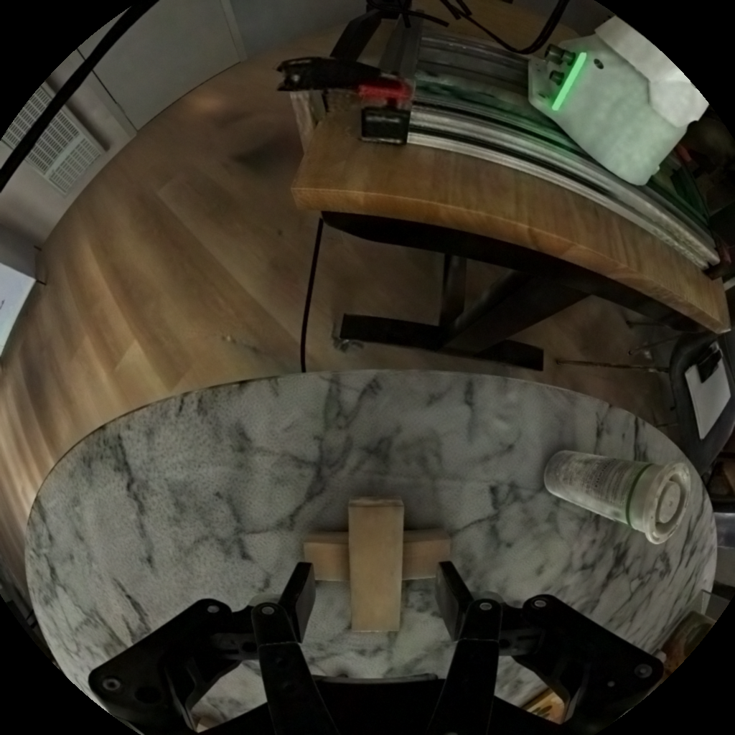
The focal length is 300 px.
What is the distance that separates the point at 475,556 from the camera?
14.3 centimetres

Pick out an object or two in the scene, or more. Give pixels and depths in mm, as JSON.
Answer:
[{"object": "small white bottle", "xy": [626, 492], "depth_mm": 81}, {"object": "wooden block", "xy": [375, 604], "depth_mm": 112}]

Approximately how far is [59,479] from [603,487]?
0.379m

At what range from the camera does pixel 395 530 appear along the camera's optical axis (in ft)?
0.385

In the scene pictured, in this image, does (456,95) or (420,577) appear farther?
(456,95)

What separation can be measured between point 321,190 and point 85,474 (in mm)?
295

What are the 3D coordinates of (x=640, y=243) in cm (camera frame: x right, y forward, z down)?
(29.2, 20.2, -13.2)

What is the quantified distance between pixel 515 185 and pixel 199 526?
35.3cm

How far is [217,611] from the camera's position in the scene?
0.065 meters

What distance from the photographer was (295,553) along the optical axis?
0.143m

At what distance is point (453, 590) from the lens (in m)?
0.088

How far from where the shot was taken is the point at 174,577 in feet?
0.454

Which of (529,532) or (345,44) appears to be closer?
(529,532)

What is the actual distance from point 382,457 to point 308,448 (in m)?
0.039

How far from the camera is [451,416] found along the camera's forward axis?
0.154 m

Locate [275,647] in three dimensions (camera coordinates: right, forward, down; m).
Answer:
(-0.024, 0.050, 0.072)

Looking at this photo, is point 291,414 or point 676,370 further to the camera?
point 676,370

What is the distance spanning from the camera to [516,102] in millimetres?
228
